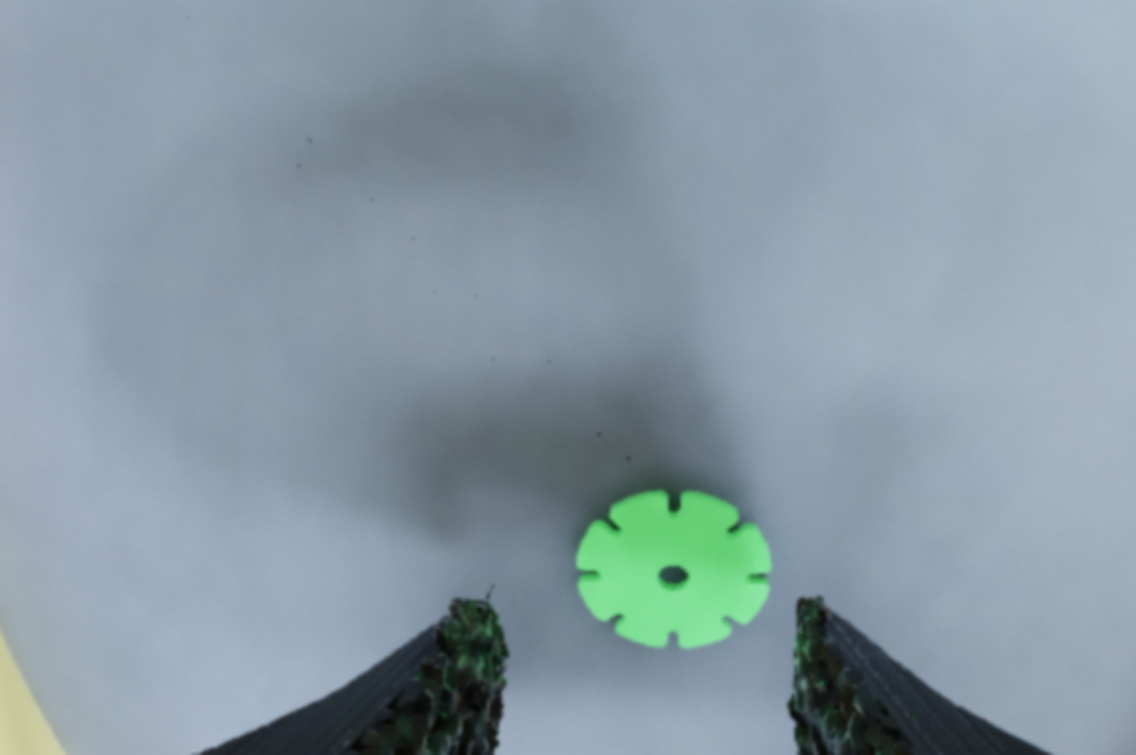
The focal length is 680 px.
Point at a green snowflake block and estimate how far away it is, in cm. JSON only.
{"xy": [635, 555], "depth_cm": 11.0}
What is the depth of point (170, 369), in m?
0.107
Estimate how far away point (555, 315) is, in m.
0.101
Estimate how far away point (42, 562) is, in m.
0.129
